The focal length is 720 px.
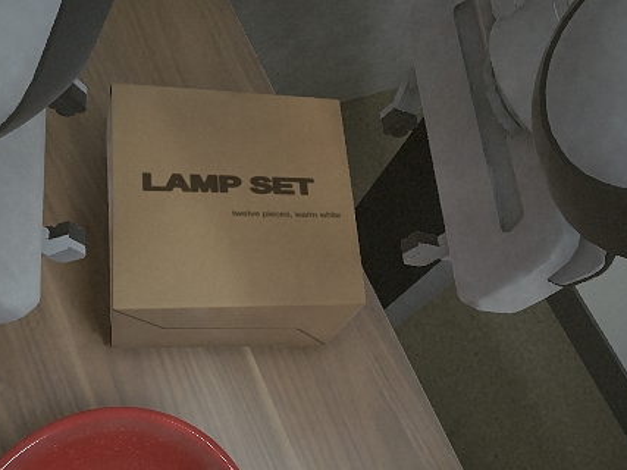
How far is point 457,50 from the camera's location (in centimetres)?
40.7

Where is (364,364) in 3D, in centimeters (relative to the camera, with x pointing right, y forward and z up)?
(3.7, 52.0, -9.4)

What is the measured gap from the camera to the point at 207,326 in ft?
1.472

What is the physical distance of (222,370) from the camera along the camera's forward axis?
0.490m

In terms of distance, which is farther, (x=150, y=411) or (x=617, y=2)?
(x=150, y=411)

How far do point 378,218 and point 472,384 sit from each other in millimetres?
673

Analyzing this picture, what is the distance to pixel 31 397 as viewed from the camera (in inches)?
17.71

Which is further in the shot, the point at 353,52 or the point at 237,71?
the point at 353,52

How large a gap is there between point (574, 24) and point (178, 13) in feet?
1.484

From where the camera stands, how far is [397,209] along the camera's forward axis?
923 mm

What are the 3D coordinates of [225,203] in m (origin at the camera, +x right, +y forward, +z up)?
(-0.054, 0.443, 0.019)

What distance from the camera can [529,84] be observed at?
1.086ft

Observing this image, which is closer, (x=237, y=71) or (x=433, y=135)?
(x=433, y=135)

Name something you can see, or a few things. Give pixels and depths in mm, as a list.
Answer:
- cardboard box (266, 182): 457 mm

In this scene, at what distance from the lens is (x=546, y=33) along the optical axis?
321mm

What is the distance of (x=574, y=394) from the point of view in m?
1.562

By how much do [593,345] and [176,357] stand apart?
1.286 meters

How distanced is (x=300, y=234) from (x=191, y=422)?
0.144 meters
